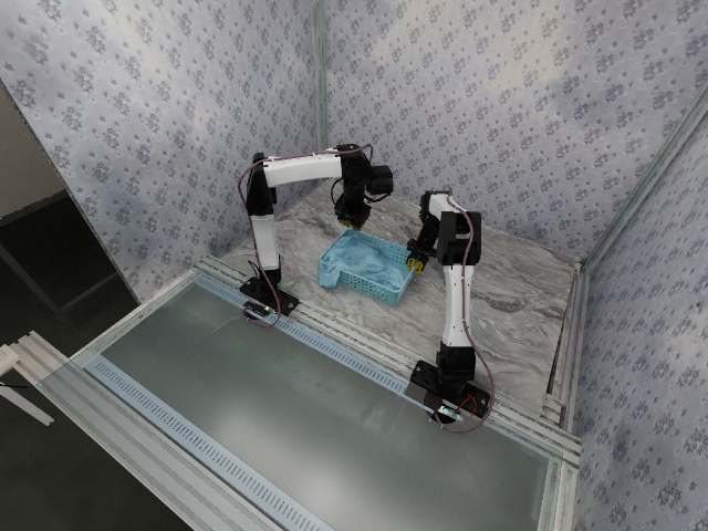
> What's the range from the camera to the point at column 52, row 173, in centimetres?
154.8 cm
> Quick one: depth of the light blue plastic basket at column 350, row 281, in centimetres?
112.0 cm
> Based on this photo, what's the distance between the light blue plastic basket at column 350, row 281 and the point at column 586, row 3, in centimetres?
100.5 cm
